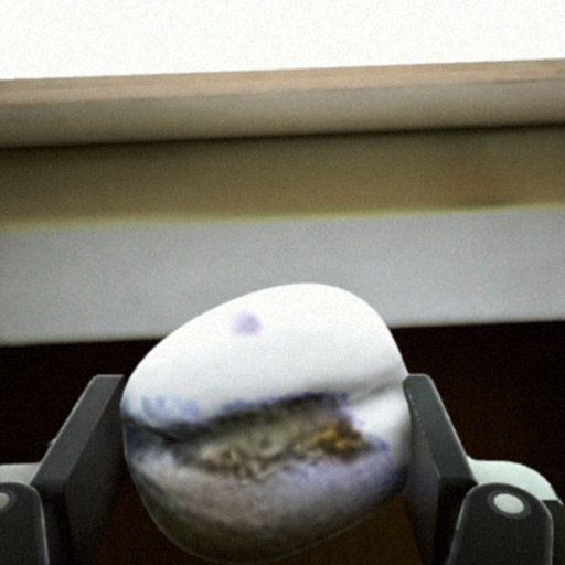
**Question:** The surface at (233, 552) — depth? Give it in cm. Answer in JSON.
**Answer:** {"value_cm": 10.9}

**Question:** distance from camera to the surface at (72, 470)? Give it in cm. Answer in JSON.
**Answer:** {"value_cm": 9.4}

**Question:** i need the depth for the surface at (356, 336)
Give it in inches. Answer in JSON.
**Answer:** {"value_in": 4.5}

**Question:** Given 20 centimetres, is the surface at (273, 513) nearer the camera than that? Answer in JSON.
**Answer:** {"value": true}

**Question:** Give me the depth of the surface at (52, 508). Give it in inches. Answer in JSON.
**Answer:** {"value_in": 3.6}

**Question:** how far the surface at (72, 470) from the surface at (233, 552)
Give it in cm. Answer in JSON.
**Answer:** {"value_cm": 3.5}

